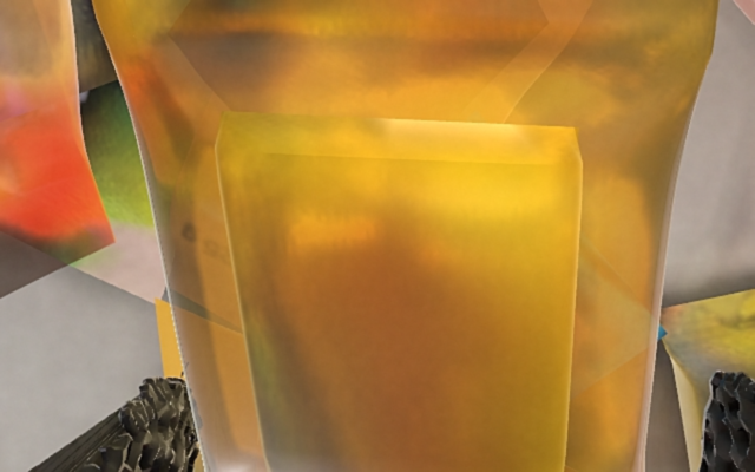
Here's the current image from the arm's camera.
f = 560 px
Am I, at my fingertips, closer than 17 centimetres to point x=89, y=116? Return a boolean.
True

Am I, at my fingertips, closer than 5 centimetres to point x=140, y=244? Return a boolean.
False

Am I, at my fingertips, closer than 3 centimetres to point x=143, y=266? Return a boolean.
False

